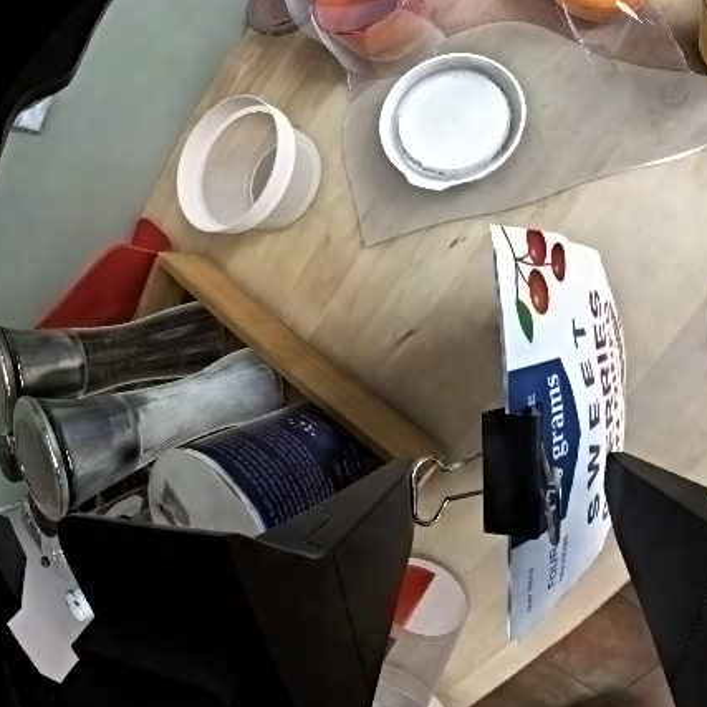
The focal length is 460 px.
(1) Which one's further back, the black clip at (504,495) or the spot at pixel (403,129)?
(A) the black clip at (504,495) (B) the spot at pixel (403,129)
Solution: (B)
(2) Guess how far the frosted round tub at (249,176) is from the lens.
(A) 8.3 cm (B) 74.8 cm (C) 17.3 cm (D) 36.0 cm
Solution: (D)
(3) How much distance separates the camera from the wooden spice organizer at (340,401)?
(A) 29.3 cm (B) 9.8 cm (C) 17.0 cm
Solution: (A)
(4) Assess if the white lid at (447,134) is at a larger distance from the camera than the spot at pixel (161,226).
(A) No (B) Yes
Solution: (A)
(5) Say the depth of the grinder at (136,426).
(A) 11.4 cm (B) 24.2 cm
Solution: (B)
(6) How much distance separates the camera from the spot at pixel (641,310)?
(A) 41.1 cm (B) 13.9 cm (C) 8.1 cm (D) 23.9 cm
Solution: (D)
